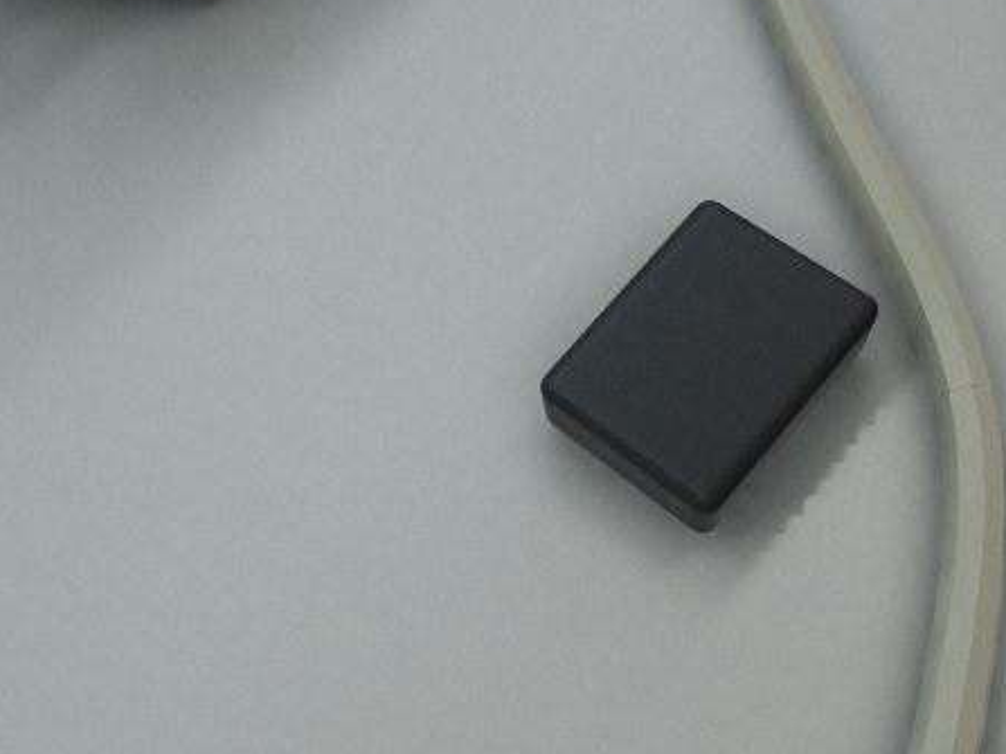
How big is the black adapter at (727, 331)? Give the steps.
Physical span ≈ 4.9 cm
Edge pixels: (614, 470), (795, 250)
Apparent span = sqrt((795 - 614)^2 + (470 - 250)^2) = 285 px
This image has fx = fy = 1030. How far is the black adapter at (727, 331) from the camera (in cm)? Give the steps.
Distance from the camera = focal length * physical span / apparent span = 1030 * 4.9 / 285 = 17.7 cm
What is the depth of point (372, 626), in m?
0.180
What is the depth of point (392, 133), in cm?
21.9
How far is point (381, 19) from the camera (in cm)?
23.0
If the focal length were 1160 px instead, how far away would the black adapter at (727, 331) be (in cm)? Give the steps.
Distance from the camera = focal length * physical span / apparent span = 1160 * 4.9 / 285 = 19.9 cm
